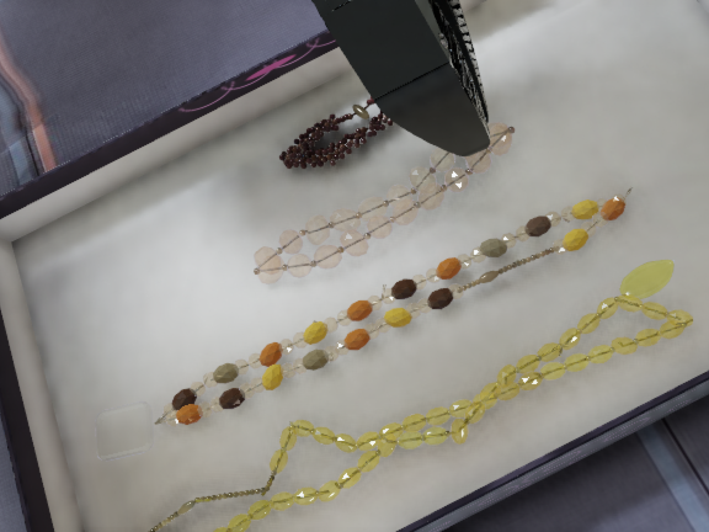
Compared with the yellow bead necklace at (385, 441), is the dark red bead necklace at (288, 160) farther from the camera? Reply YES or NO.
YES

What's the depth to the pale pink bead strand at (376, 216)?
30.7 centimetres

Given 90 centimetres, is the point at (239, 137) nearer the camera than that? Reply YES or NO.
YES

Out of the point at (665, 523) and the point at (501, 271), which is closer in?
the point at (665, 523)

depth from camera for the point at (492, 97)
33.3 centimetres

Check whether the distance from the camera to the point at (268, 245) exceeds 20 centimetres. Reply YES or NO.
YES

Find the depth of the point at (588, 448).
25.2 centimetres

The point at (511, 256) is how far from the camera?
30.1 centimetres

